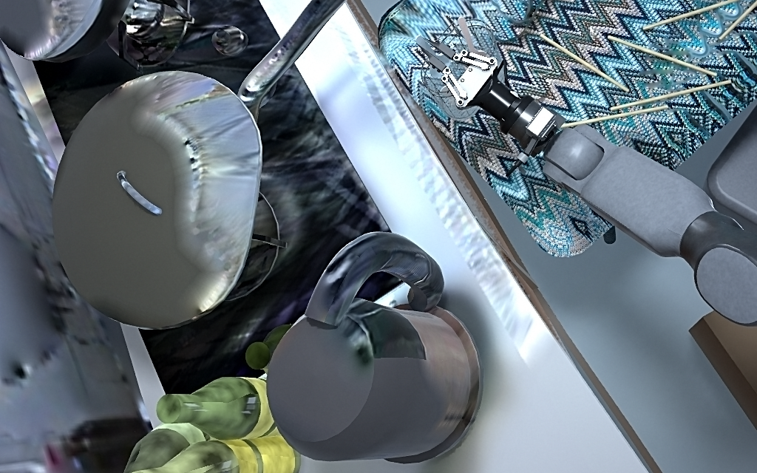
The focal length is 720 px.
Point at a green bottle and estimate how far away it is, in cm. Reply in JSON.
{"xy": [228, 404], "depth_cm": 79.4}
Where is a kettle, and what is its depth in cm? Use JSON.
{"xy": [334, 376], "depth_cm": 67.0}
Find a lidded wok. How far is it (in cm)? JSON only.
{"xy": [172, 159], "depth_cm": 86.0}
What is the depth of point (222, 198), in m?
0.844
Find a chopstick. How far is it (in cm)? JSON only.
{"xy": [645, 110], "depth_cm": 125.0}
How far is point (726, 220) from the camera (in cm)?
85.6
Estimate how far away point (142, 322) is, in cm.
88.2
